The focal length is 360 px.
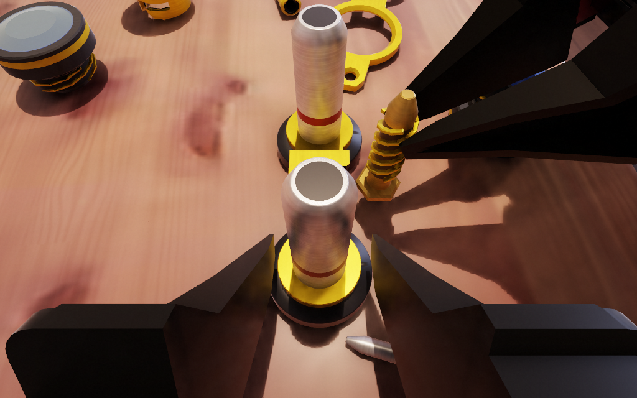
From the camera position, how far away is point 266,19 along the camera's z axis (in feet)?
0.87

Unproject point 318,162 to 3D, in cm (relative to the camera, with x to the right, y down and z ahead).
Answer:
(0.0, -1.0, 10.2)

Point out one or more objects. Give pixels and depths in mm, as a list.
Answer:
- screw (376, 180): 157 mm
- pin (374, 344): 143 mm
- yellow toy bracket (330, 264): 124 mm
- ring bridge (362, 66): 227 mm
- round black toy (51, 41): 196 mm

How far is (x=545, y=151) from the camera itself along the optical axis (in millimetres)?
130

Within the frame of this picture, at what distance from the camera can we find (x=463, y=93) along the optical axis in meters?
0.14

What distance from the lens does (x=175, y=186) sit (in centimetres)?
19.1

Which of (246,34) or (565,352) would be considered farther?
(246,34)

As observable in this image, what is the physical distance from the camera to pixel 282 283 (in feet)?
0.48

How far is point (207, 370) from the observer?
8.0 centimetres

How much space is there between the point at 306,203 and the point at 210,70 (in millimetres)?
178

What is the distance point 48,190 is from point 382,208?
173mm

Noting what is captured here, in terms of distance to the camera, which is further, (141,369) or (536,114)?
(536,114)

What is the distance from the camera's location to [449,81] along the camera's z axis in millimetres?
135

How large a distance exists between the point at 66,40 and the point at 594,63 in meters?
0.24

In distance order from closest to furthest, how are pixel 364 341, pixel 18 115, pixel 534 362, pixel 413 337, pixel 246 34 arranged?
pixel 534 362, pixel 413 337, pixel 364 341, pixel 18 115, pixel 246 34

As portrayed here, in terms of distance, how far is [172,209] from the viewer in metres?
0.18

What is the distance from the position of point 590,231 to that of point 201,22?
0.899 feet

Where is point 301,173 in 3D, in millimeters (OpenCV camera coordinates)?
(-5, -7, 100)
